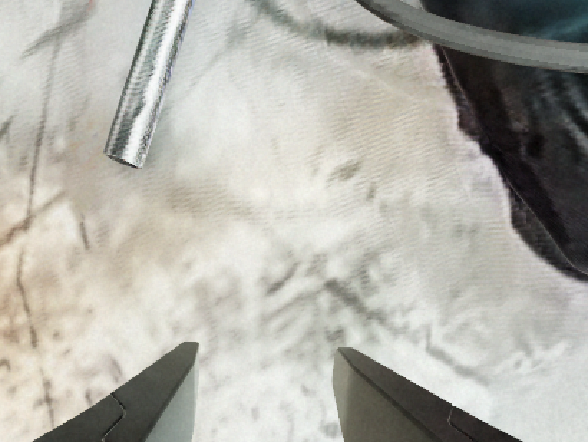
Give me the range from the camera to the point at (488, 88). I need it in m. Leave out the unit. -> 0.229
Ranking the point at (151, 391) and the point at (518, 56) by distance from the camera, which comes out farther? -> point at (518, 56)
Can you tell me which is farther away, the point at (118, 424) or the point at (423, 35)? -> point at (423, 35)
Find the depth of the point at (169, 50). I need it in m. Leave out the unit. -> 0.230
